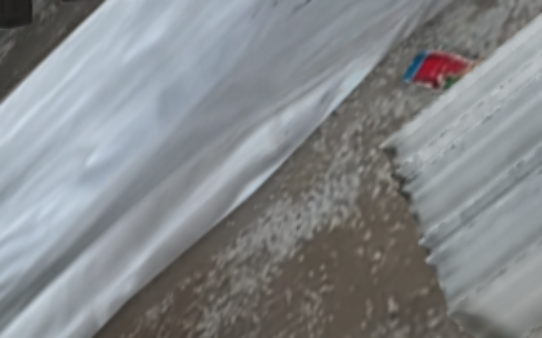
**Compare point column 225, row 18 with point column 16, row 116: which one is closer to the camera?
[A] point column 225, row 18
[B] point column 16, row 116**
[A]

**Estimate the true distance between point column 120, row 69 and point column 52, row 335.
[A] 402 millimetres
[B] 213 millimetres
[C] 113 millimetres**
[B]

**I want the one farther from the camera, point column 512, row 175 or point column 4, row 196.
[A] point column 4, row 196
[B] point column 512, row 175**
[A]

**How long would a straight line from point column 16, row 116 to point column 4, row 196 be?
[A] 28 millimetres
[B] 48 millimetres
[C] 82 millimetres**
[C]

**Is point column 52, row 335 in front of point column 525, row 276, as seen from the camera?
[A] No
[B] Yes**
[A]

**Let me know the depth of point column 120, row 69.
[A] 215 millimetres
[B] 839 millimetres
[C] 109 millimetres
[D] 424 millimetres**
[B]

**What is the Euclidean distance between point column 225, row 18 and point column 525, row 276?
[A] 1572 millimetres
[B] 805 millimetres
[C] 412 millimetres**
[C]

